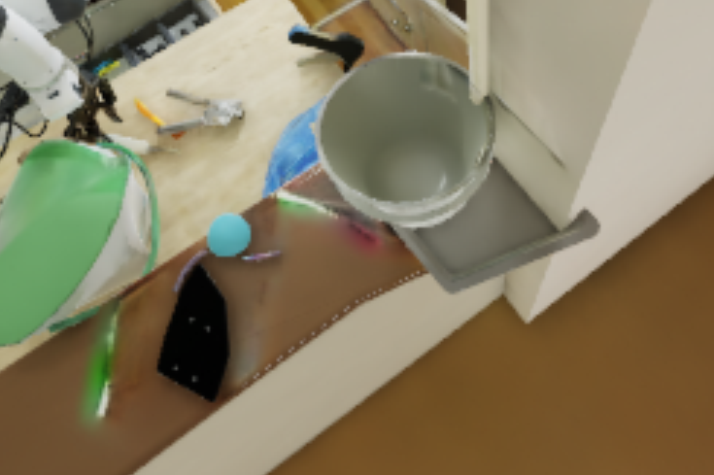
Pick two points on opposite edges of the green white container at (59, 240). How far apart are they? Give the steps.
Physical size ≈ 31.8 cm
Edge pixels: (64, 140), (64, 326)
Apparent size = 326 − 140 = 186 px
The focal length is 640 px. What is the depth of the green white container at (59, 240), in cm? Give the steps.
Distance = focal length × physical size / apparent size = 640 × 31.8 / 186 = 109.4 cm
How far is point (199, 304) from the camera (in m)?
1.051
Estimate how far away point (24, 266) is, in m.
1.057
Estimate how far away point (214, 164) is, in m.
1.342
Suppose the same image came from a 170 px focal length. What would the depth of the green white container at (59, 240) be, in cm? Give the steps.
Distance = focal length × physical size / apparent size = 170 × 31.8 / 186 = 29.1 cm
